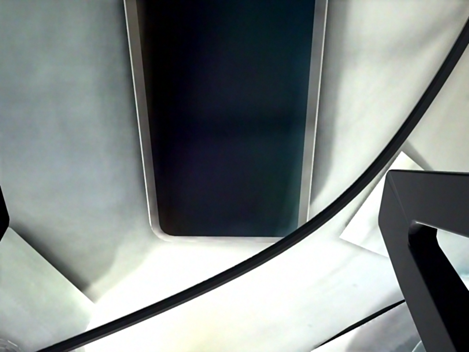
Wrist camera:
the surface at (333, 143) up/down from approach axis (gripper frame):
0.023 meters down
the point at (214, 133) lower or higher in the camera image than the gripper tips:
higher
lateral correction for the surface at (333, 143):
right
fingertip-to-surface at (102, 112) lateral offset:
0.057 meters left
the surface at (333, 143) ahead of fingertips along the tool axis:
0.106 meters
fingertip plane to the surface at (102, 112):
0.105 meters
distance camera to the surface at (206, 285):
0.153 meters
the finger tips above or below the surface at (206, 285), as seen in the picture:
above
